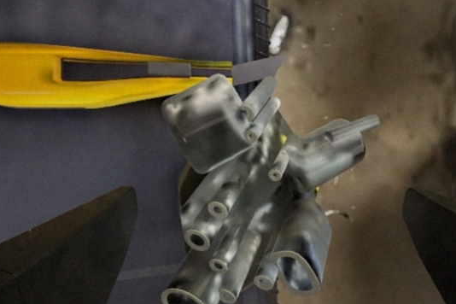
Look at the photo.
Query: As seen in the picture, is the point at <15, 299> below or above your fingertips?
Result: Below
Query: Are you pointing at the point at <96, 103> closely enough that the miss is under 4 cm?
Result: No
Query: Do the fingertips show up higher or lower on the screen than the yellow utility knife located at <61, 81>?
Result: Lower
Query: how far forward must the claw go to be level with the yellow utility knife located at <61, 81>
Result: Roughly 3.8 cm
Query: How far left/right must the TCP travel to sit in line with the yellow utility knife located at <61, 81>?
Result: Left by 7.9 cm
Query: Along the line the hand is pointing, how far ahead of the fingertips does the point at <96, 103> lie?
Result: Roughly 4.0 cm
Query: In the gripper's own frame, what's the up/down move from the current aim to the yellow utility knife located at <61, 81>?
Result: Up by 3.2 cm
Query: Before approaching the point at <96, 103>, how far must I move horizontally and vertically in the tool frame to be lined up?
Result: Left by 6.8 cm and up by 2.2 cm
